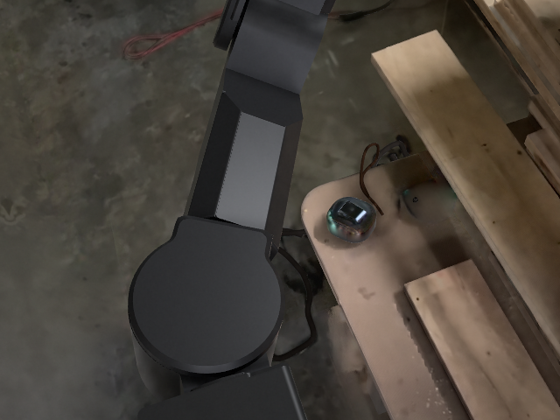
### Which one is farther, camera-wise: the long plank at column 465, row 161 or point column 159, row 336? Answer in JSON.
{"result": "long plank at column 465, row 161"}

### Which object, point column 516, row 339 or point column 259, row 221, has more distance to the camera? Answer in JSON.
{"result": "point column 516, row 339"}

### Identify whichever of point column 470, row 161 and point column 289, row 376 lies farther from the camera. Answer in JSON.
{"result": "point column 470, row 161"}

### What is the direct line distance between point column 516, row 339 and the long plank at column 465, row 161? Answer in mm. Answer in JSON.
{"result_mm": 243}

